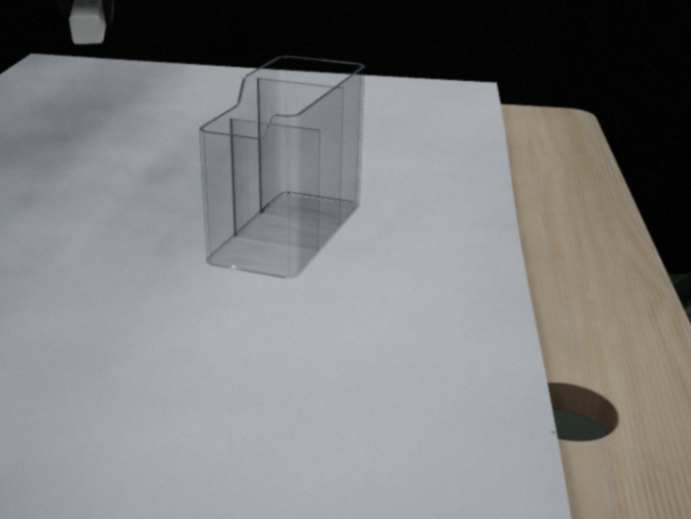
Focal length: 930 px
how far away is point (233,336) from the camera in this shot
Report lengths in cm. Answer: 48.8 cm.
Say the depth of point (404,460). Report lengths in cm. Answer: 39.8 cm.
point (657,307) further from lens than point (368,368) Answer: Yes.
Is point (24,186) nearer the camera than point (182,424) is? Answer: No.
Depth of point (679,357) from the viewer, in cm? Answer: 52.3 cm.
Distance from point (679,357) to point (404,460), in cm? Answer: 20.7 cm.
